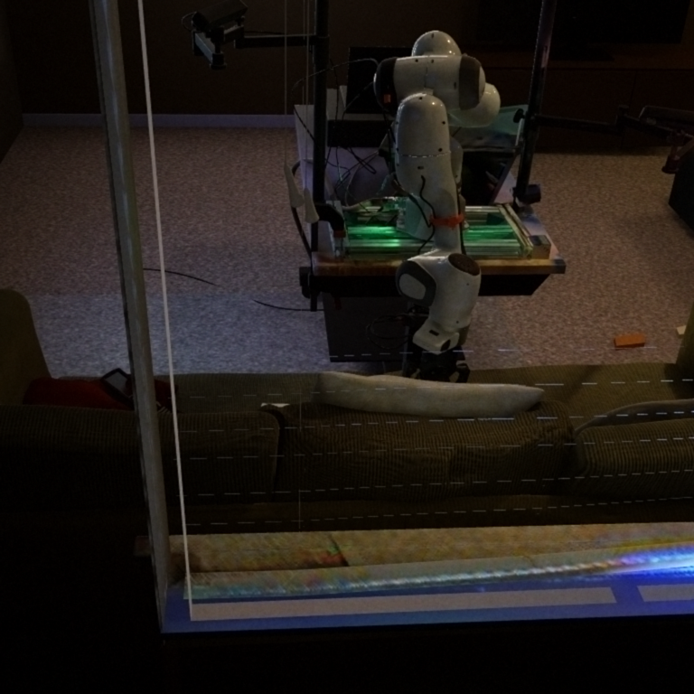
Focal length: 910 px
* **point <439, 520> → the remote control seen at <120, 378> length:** 0.99 m
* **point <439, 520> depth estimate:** 1.53 m
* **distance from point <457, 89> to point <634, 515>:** 0.87 m
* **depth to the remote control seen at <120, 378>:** 2.20 m
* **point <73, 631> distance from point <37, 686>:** 0.17 m
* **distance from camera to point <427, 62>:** 1.80 m
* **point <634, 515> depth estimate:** 1.53 m
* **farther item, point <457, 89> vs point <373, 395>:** point <457, 89>
